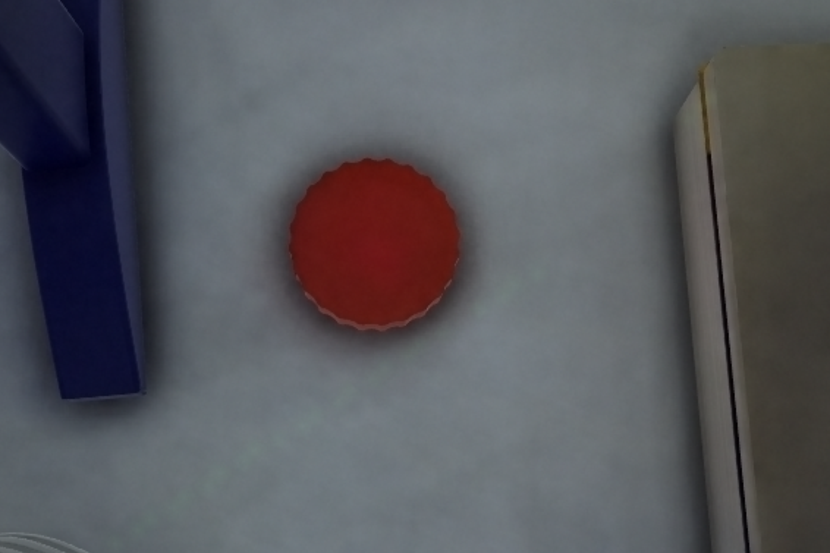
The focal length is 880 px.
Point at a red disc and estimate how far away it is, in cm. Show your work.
Position in the image: (342, 229)
Edges: (289, 244), (457, 244)
Size in pixels = 457 − 289 = 168 px
Actual size ≈ 3.2 cm
Distance = focal length × actual size ÷ size in pixels = 880 × 3.2 ÷ 168 = 16.8 cm
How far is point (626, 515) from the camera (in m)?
0.168
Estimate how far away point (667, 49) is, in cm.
17.9
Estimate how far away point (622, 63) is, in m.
0.178
